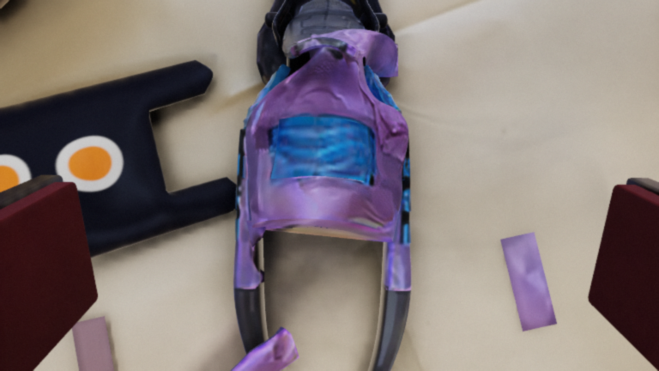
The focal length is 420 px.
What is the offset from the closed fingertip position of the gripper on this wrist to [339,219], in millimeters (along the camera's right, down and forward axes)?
(0, 0, 55)

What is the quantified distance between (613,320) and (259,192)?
104mm

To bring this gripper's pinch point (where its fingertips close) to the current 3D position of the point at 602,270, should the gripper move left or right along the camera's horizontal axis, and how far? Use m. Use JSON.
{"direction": "right", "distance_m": 0.046}

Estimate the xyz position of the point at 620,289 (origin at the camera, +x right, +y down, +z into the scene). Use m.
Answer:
(0.048, 0.017, 0.070)

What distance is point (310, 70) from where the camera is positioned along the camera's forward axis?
0.133m

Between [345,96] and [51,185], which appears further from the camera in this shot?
[345,96]

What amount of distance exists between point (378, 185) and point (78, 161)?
115 mm

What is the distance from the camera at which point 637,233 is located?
66 millimetres

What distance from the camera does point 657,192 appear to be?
6.6 cm

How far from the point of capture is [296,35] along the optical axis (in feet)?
0.512

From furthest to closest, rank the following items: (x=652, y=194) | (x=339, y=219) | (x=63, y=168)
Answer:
(x=63, y=168) > (x=339, y=219) > (x=652, y=194)

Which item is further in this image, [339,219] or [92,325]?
[92,325]

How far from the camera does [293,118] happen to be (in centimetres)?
13.6

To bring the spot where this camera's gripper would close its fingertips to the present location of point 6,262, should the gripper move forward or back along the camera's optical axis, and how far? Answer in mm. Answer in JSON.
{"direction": "back", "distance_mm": 19}

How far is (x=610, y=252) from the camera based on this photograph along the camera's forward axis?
0.073 m

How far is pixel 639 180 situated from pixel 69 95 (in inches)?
7.62

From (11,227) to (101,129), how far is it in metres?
0.124

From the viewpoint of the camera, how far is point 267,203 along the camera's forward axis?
0.140 meters

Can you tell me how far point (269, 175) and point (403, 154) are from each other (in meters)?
0.049

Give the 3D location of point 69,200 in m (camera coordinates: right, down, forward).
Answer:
(-0.043, 0.002, 0.070)

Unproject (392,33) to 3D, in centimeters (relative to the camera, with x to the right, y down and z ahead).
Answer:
(2.7, -6.4, 17.8)

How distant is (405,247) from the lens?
15.4 cm

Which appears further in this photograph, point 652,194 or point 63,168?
point 63,168

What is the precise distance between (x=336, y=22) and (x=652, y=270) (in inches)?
5.27

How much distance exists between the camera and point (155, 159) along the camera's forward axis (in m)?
0.170

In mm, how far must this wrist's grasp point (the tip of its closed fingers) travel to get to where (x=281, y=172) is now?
66

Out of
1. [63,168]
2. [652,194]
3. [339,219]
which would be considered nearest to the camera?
[652,194]
